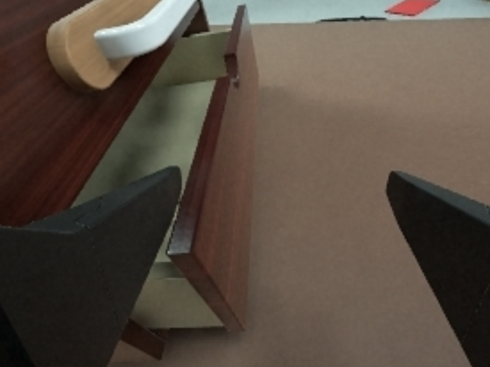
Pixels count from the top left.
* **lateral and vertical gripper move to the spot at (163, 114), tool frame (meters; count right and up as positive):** (-0.14, -0.04)
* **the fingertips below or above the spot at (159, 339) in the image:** above
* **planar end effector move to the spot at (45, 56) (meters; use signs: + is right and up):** (-0.10, 0.05)
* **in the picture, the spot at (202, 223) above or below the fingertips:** below
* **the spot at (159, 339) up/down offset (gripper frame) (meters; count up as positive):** -0.12
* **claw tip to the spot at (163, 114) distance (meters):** 0.27
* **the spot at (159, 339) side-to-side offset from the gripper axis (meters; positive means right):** -0.07
